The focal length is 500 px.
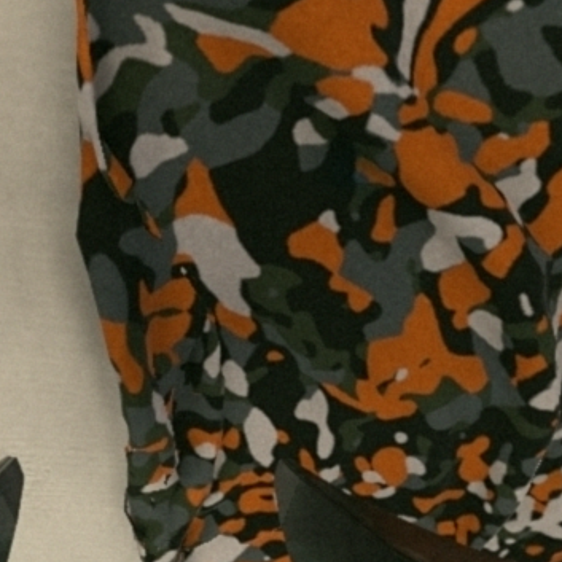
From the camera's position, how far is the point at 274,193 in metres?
0.20

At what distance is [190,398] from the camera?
0.22m

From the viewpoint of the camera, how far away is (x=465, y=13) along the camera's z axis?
7.47 inches

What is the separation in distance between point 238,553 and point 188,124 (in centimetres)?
23.3

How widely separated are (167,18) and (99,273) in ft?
0.24

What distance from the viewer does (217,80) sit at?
170 mm

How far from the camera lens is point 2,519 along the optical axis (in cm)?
10.5

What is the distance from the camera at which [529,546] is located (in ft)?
1.04

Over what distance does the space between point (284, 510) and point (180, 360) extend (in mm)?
96

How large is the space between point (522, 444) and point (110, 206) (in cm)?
22.3

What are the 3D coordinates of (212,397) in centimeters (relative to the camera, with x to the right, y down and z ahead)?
(-3.3, 5.4, 22.2)

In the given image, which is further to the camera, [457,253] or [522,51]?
[457,253]

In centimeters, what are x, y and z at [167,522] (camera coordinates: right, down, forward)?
(-5.7, 12.3, 23.1)

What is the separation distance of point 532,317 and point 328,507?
0.512 ft

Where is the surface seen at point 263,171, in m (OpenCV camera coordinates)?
(-0.010, -0.037, 0.194)

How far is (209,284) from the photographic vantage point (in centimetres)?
20.2

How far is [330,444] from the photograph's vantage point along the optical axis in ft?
0.81

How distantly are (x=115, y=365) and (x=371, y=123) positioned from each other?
11.3cm

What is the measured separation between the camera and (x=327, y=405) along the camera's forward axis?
0.789ft
